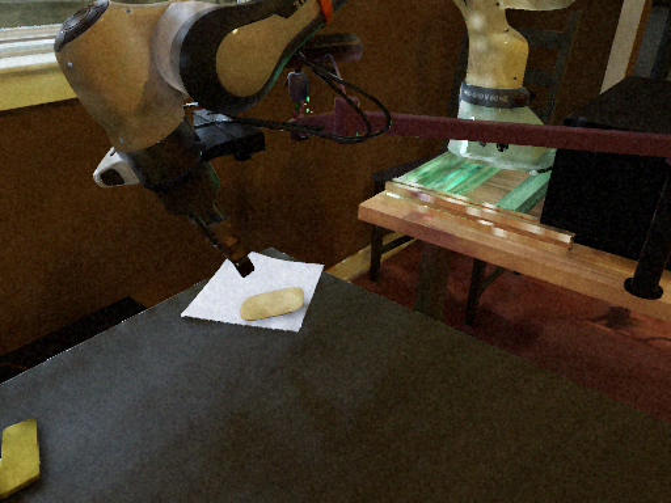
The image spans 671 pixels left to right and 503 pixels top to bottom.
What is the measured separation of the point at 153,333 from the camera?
0.747 meters

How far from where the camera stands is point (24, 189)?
45.84 inches

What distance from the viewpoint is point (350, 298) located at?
0.835 m

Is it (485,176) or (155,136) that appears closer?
(155,136)

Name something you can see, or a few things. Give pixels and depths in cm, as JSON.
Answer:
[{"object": "white paper", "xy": [222, 305], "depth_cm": 80.3}, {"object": "yellow rectangular block", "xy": [26, 453], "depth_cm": 55.9}]

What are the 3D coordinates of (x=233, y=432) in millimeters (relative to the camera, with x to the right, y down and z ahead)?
(-110, 196, 600)

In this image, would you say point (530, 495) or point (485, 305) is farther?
point (485, 305)

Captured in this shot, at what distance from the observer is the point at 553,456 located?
1.919 feet

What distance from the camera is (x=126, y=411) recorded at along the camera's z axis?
62.2 cm

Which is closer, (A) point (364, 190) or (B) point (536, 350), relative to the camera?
(B) point (536, 350)

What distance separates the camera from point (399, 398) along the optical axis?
65.3 cm

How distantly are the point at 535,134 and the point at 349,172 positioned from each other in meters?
1.355

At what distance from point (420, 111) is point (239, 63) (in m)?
1.884

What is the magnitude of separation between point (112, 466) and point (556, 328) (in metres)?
1.799

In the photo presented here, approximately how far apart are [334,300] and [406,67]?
153.2 centimetres

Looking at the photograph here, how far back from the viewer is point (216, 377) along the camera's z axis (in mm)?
675

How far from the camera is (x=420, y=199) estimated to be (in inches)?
40.51

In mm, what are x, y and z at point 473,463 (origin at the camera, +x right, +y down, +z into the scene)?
(143, 218, 574)
